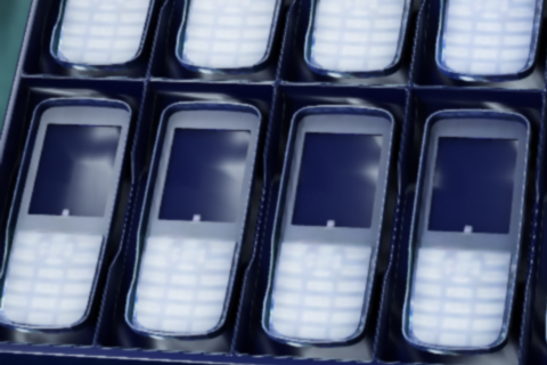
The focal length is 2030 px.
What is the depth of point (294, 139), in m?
0.981
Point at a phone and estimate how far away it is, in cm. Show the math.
Position in the image: (201, 260)
Endpoints: (141, 211), (248, 229)
Size in pixels = √((248 - 141)² + (229 - 211)²) = 109 px
Physical size ≈ 5.4 cm
Depth = focal length · physical size / size in pixels = 2030 · 5.4 / 109 = 100.6 cm
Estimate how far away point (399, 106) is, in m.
0.984
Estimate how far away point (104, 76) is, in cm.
100.1
